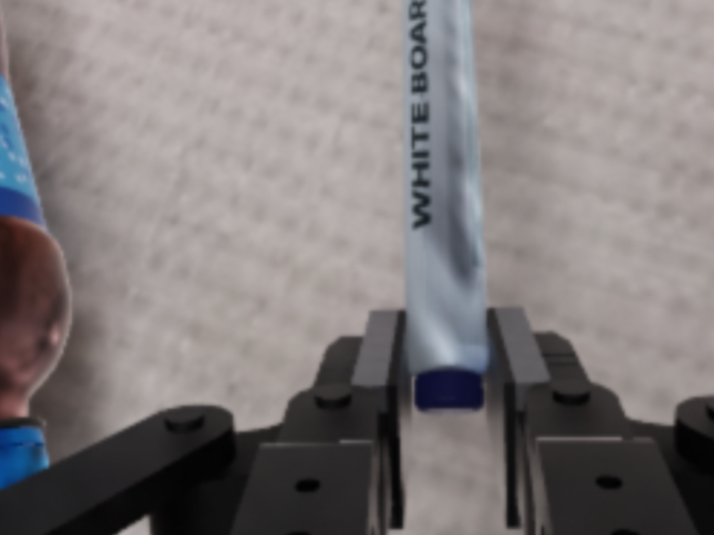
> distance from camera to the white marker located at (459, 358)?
144 millimetres.
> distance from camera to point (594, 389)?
115 millimetres.
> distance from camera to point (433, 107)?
158 millimetres.
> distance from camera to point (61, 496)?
96 millimetres.
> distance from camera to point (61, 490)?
97 millimetres.
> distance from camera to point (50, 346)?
196 millimetres.
